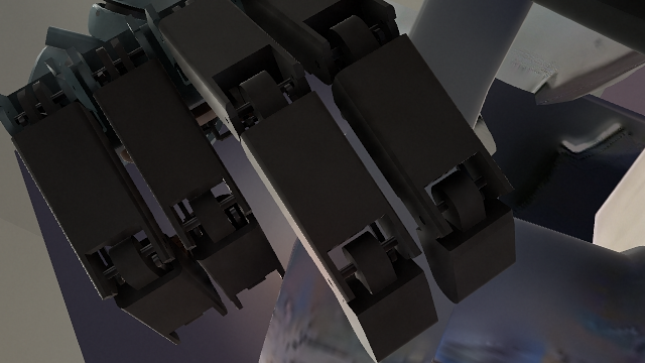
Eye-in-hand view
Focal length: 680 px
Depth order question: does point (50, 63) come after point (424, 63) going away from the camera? Yes.
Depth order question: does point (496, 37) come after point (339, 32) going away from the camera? Yes.
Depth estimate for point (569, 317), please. 18.3 cm.
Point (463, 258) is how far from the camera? 16.6 cm.
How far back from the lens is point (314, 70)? 17.4 cm.
